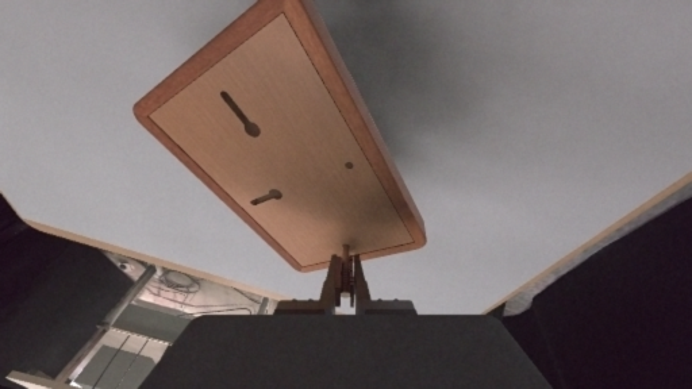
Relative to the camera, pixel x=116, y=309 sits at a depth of 53 in.
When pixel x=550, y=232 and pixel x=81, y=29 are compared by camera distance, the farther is pixel x=550, y=232.
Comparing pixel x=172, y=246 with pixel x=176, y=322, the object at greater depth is pixel x=176, y=322.
